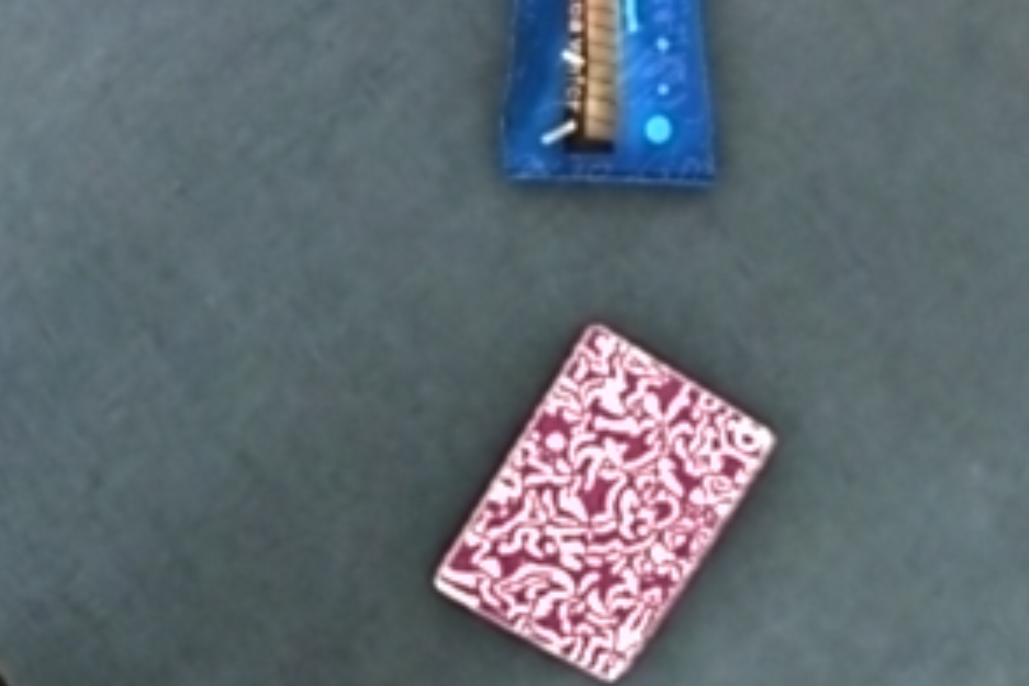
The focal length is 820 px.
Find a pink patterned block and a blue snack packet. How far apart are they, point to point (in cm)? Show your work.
Pink patterned block: pixel (663, 491), depth ≈ 23.2 cm
Blue snack packet: pixel (610, 12), depth ≈ 22.2 cm
Offset in the image plane ≈ 13.9 cm
Depth offset = 23.2 - 22.2 = 1.0 cm
Straight-line distance = √(offset in the image plane² + depth offset²) = √(13.9² + 1.0²) = 13.9 cm
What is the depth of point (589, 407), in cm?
23.1
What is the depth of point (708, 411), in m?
0.231
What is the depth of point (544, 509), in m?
0.232
